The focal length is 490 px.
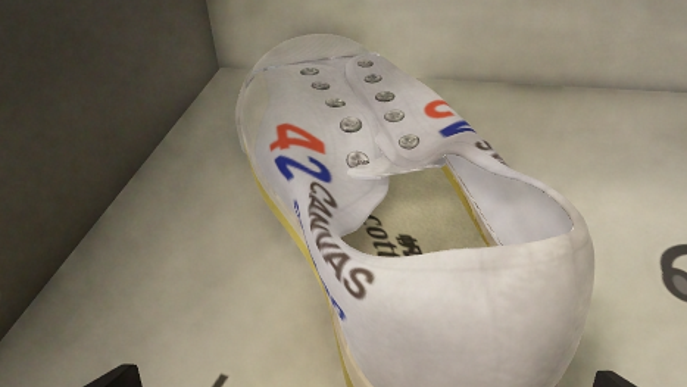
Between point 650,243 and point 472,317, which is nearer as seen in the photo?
point 472,317

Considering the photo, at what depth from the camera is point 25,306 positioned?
0.19m

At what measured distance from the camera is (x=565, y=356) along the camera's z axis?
0.351 feet

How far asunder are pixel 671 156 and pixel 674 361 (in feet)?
0.44

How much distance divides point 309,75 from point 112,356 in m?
0.15

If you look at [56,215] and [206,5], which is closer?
[56,215]

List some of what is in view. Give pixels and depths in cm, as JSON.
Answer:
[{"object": "white canvas shoe", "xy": [412, 272], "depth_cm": 11.3}]

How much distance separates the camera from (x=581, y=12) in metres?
0.29

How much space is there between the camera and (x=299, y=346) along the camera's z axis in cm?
17.0

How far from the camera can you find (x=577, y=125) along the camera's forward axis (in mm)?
276

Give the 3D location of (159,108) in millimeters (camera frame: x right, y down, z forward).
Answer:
(-99, -46, 274)

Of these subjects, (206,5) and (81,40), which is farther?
(206,5)

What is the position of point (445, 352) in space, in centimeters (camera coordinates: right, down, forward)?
(2.2, 3.5, 10.6)

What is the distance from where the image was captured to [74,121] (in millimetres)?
209

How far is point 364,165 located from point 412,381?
9.9 centimetres

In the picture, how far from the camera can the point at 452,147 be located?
0.18 m

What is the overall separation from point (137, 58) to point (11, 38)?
7.7 centimetres

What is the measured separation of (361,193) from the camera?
189mm
